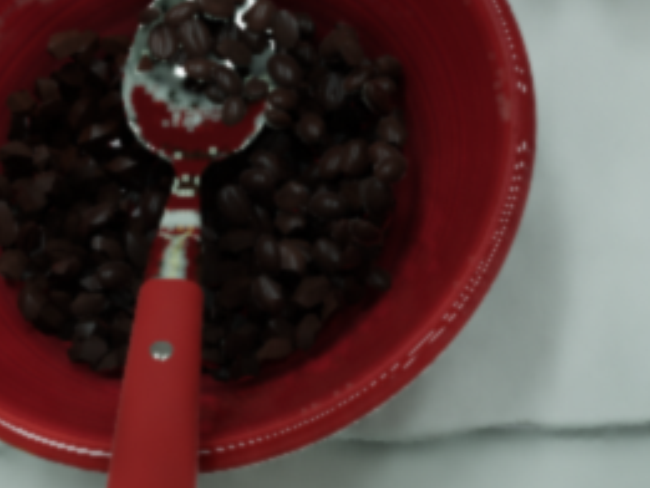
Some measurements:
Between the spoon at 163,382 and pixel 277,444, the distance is 25 mm.
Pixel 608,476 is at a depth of 205 mm.
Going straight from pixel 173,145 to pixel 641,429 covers 149 mm.
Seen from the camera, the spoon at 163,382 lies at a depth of 149 mm.
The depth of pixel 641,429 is 208 mm.
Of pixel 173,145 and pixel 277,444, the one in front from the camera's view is pixel 277,444.
